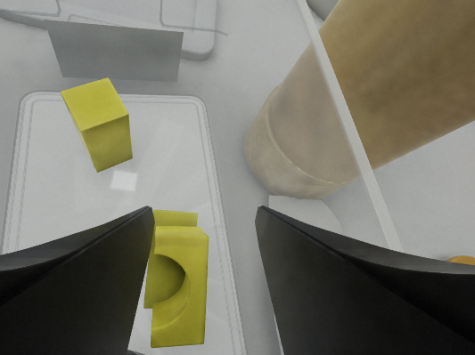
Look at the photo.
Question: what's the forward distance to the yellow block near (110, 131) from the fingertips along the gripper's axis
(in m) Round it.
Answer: About 0.06 metres, forward only.

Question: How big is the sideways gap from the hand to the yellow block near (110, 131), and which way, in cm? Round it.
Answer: 6 centimetres left.

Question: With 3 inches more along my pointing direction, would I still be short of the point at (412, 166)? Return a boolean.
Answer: true

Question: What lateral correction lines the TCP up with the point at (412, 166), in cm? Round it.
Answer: Looks like 22 centimetres right.

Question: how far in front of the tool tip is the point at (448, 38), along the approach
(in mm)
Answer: 25 millimetres ahead.

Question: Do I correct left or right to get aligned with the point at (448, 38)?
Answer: Right for the point at (448, 38).

